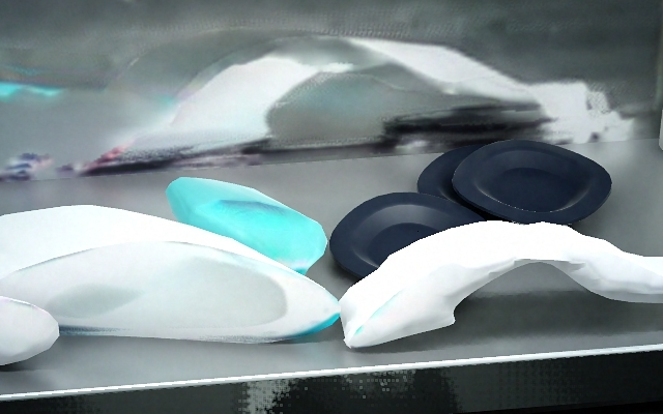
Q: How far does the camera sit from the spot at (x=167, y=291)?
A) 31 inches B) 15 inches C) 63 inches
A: A) 31 inches
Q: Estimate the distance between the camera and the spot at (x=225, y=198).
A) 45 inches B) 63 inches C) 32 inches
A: C) 32 inches
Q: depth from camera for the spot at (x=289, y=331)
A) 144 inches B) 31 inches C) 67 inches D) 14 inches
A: B) 31 inches
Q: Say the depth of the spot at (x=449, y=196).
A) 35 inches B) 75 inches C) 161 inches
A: A) 35 inches
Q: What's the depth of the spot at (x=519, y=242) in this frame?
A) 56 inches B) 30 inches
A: B) 30 inches
